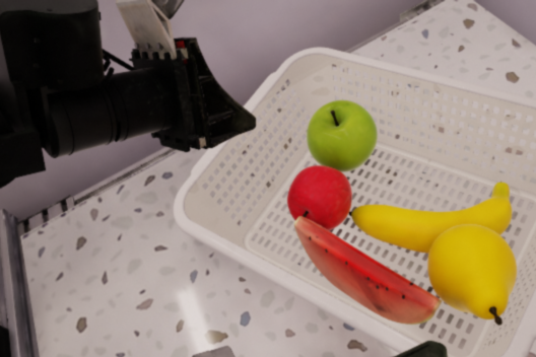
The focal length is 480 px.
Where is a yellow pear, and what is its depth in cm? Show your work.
Position in the image: (463, 267)
Opposite edges: (457, 309), (487, 228)
Size in the image = √((487 − 457)² + (309 − 228)²) = 86 px
True size ≈ 7.5 cm
Distance = focal length × true size / size in the image = 480 × 7.5 / 86 = 41.9 cm
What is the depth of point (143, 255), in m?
0.592
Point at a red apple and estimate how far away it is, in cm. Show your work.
Position in the image: (319, 184)
Opposite edges: (290, 186), (351, 205)
Size in the image = √((351 − 290)² + (205 − 186)²) = 64 px
True size ≈ 6.6 cm
Distance = focal length × true size / size in the image = 480 × 6.6 / 64 = 49.5 cm
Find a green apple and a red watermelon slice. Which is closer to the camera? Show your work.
Green apple: at (345, 123), depth ≈ 51.8 cm
Red watermelon slice: at (414, 301), depth ≈ 40.7 cm
Compare the depths: 40.7 < 51.8
Closer: red watermelon slice
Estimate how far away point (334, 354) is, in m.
0.474
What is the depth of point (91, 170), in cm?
71.2
